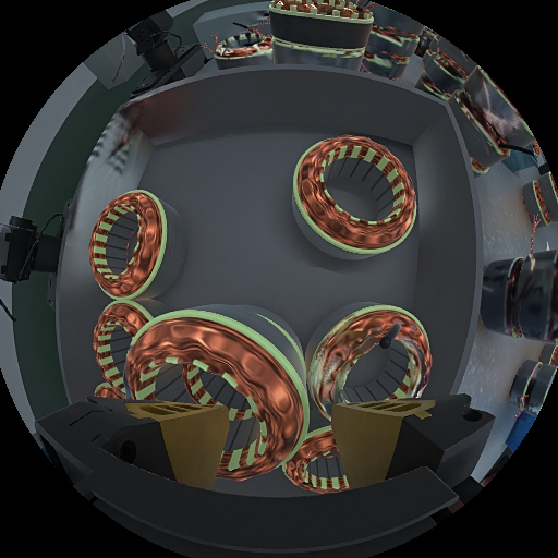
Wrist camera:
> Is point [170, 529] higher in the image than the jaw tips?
No.
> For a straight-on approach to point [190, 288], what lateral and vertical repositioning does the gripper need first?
Left 0.095 metres / up 0.078 metres.
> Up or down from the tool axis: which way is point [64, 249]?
Up.
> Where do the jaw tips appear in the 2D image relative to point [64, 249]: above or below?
Below.
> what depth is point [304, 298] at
Approx. 0.193 metres.
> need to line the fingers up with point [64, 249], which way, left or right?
Left.
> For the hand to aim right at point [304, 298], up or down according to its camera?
Up.
